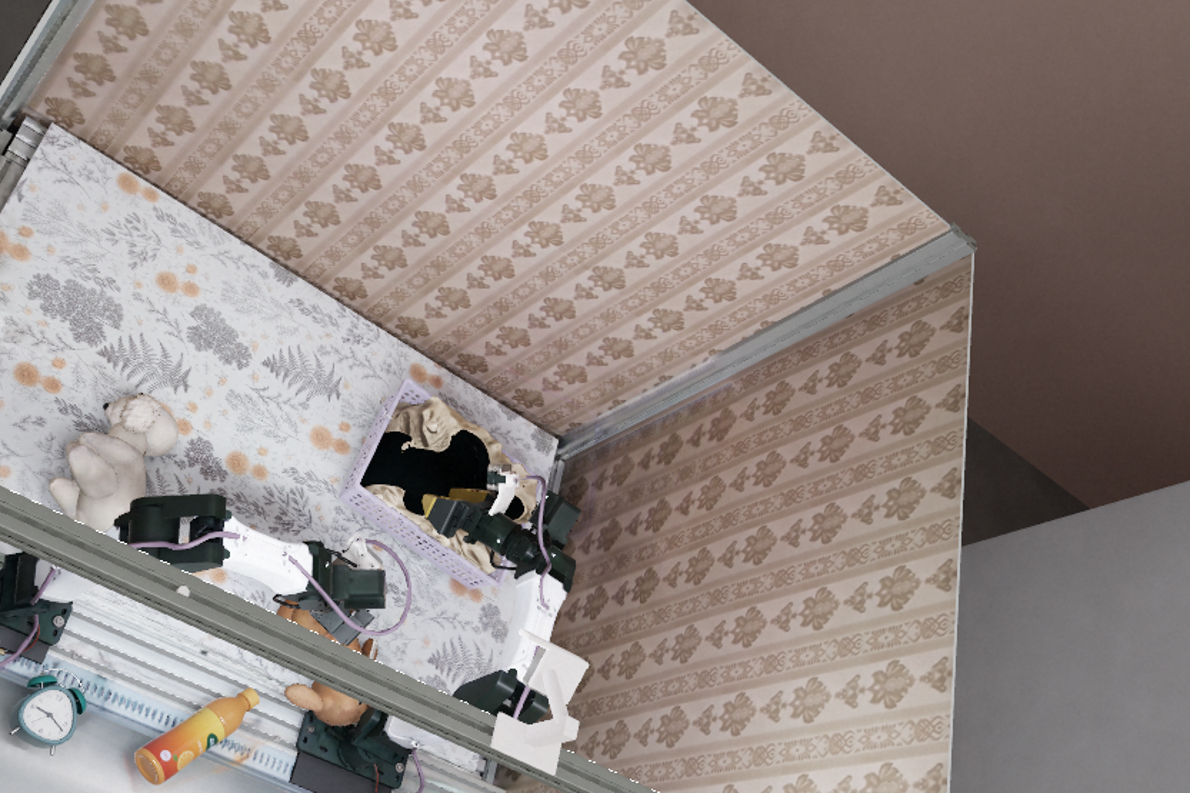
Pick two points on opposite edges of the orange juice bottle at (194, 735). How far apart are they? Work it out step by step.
Actual size ≈ 19.1 cm
Edge pixels: (140, 772), (248, 700)
Size in the image = √((248 - 140)² + (772 - 700)²) = 130 px
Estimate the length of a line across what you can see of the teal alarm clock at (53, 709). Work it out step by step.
Actual size ≈ 7.8 cm
Edge pixels: (26, 695), (76, 722)
Size in the image = √((76 - 26)² + (722 - 695)²) = 57 px
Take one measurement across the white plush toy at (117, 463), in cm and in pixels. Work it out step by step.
Actual size ≈ 12.0 cm
Edge pixels: (85, 433), (145, 488)
Size in the image = √((145 - 85)² + (488 - 433)²) = 81 px
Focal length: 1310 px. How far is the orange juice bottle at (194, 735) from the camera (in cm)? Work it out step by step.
Distance = focal length · actual size / size in the image = 1310 · 19.1 / 130 = 192.5 cm
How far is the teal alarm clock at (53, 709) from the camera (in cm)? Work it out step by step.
Distance = focal length · actual size / size in the image = 1310 · 7.8 / 57 = 179.3 cm
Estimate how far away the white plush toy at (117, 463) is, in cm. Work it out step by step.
Distance = focal length · actual size / size in the image = 1310 · 12.0 / 81 = 194.1 cm
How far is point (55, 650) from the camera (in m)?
1.92
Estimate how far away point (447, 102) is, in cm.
197.0
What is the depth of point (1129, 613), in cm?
237.1
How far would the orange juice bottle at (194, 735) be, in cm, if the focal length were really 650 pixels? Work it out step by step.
Distance = focal length · actual size / size in the image = 650 · 19.1 / 130 = 95.5 cm
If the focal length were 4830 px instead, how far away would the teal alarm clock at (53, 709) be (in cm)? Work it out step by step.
Distance = focal length · actual size / size in the image = 4830 · 7.8 / 57 = 660.9 cm
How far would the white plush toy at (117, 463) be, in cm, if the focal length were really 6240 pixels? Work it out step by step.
Distance = focal length · actual size / size in the image = 6240 · 12.0 / 81 = 924.4 cm
